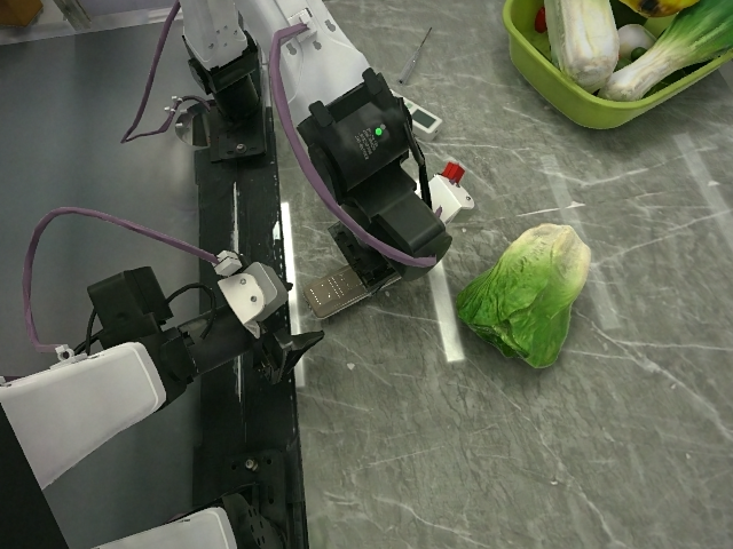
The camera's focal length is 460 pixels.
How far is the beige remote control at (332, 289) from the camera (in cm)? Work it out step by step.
Real size: about 5.2 cm
Opposite edges: (325, 275), (342, 309)
Size in pixels = sqrt((342 - 325)^2 + (309 - 275)^2) = 38 px
Depth = focal length * real size / size in pixels = 460 * 5.2 / 38 = 62.9 cm
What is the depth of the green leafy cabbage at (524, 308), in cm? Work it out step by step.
Real size: about 16.1 cm
Opposite edges: (490, 343), (587, 246)
Size in pixels = sqrt((587 - 490)^2 + (343 - 246)^2) = 137 px
Depth = focal length * real size / size in pixels = 460 * 16.1 / 137 = 54.1 cm
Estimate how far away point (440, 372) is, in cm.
56.5
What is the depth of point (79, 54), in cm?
82.3
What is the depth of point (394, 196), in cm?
38.8
